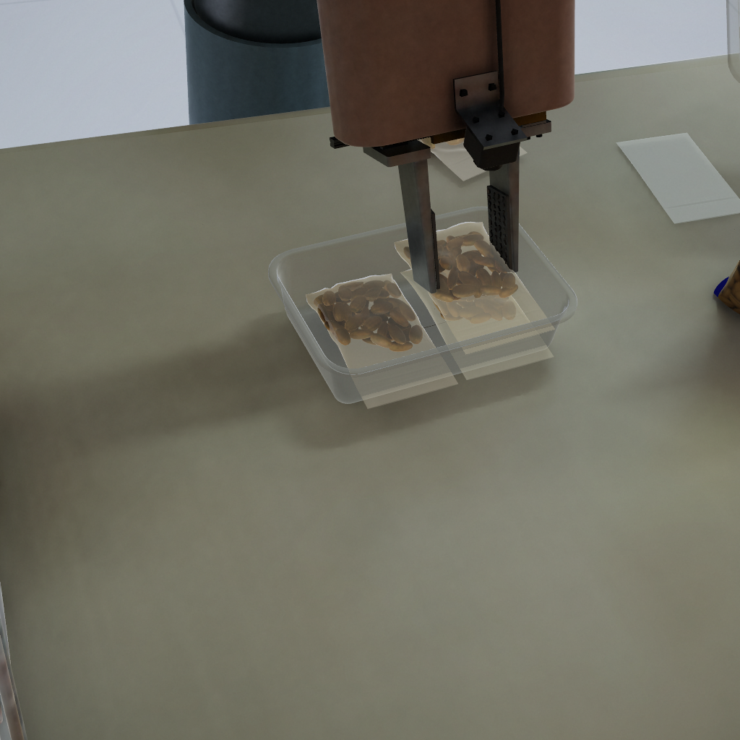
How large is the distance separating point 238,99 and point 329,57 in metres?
0.553

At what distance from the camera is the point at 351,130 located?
745mm

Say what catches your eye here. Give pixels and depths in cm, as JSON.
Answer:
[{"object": "flat white rectangle", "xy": [681, 165], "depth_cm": 97.8}]

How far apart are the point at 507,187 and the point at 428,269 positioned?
6.8 centimetres

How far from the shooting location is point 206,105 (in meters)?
1.304

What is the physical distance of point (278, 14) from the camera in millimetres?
1216

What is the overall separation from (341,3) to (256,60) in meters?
0.543

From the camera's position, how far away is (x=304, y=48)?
1235 mm

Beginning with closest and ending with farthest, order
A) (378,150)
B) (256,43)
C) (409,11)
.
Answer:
1. (409,11)
2. (378,150)
3. (256,43)

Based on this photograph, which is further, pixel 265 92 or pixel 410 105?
pixel 265 92

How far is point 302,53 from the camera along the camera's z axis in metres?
1.238

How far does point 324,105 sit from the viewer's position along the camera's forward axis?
1.290 m

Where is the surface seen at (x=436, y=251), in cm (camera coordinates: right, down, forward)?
(4.0, -7.0, 79.9)

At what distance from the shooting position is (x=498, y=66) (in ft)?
2.457

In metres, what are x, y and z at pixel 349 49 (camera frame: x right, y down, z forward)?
(-0.011, -0.172, 0.722)

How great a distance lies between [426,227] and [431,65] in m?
0.098

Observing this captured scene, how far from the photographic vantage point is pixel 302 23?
4.028 ft
